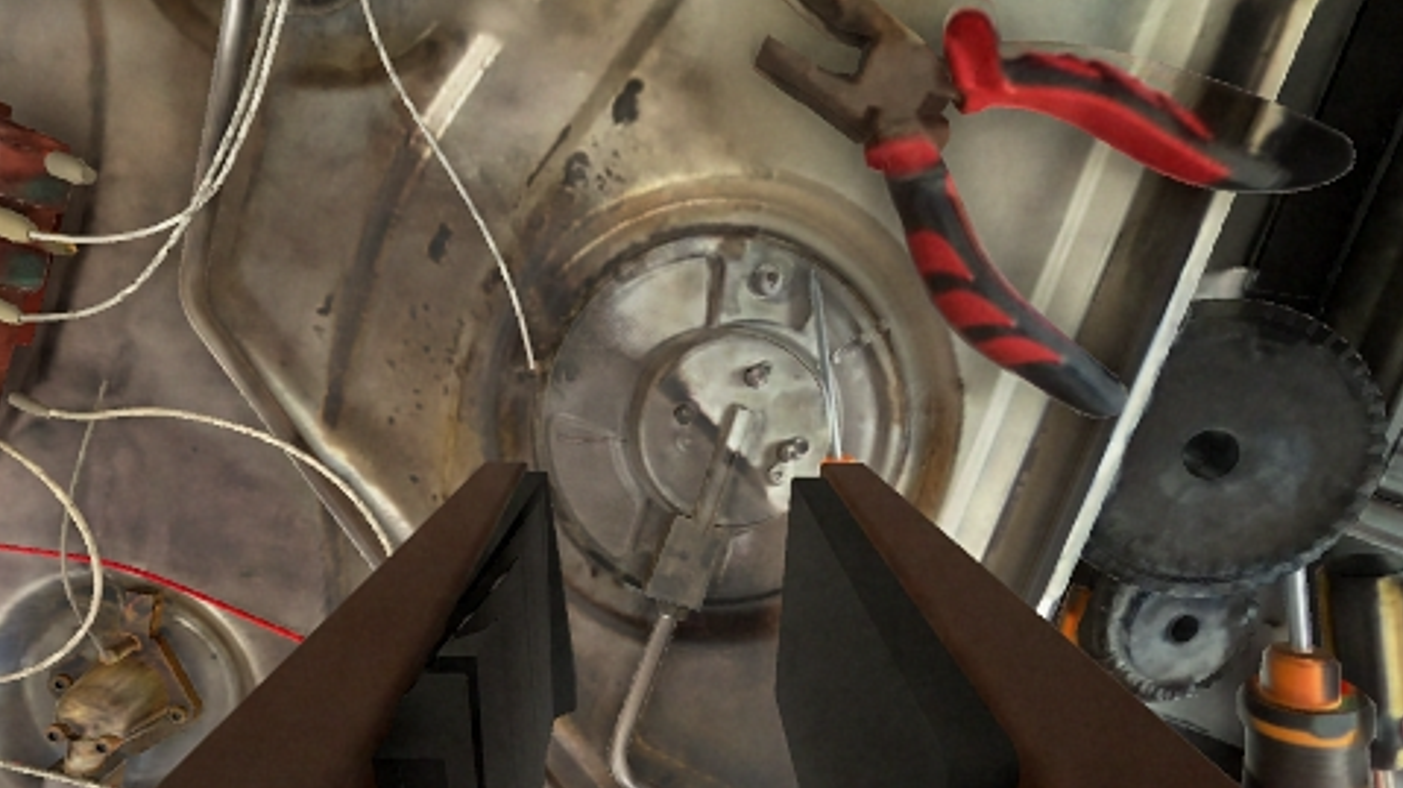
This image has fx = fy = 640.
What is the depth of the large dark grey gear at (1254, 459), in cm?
18.8
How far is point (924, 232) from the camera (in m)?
0.188
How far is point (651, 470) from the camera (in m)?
0.205
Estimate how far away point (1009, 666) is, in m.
0.032
